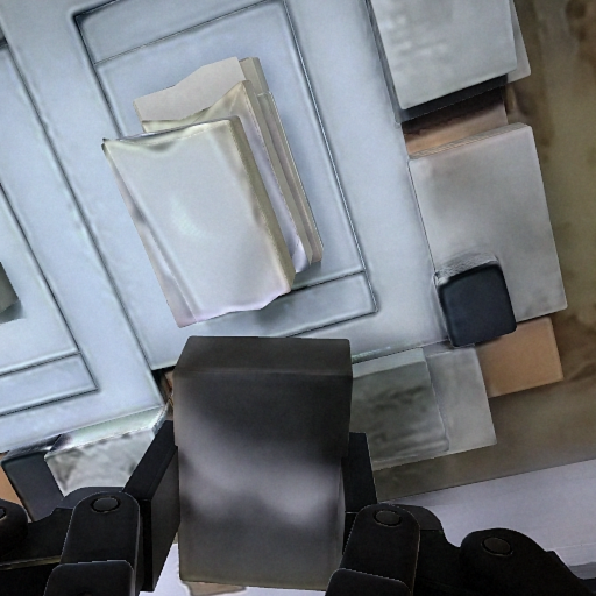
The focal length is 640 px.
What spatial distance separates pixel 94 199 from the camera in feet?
0.91

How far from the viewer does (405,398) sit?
0.28 metres

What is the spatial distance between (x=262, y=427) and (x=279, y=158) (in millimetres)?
115

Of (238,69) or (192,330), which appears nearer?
(238,69)

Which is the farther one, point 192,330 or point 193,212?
point 192,330

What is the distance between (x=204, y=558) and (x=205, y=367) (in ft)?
0.17

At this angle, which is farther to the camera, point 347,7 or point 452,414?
point 452,414

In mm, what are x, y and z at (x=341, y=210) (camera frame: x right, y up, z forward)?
(19, 37, 271)

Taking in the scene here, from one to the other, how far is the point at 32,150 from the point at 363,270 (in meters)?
0.15

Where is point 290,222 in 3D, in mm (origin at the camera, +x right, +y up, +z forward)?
(-2, 25, 211)

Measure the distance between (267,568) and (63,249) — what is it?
18.5 centimetres

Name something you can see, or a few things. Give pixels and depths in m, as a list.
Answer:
- block (284,483): 0.148 m

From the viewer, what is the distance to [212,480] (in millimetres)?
148

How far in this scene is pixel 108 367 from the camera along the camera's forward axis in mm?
306

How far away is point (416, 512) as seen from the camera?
128mm

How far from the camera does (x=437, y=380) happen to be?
0.948ft

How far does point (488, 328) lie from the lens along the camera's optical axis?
0.26 m

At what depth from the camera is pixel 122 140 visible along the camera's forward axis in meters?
0.19
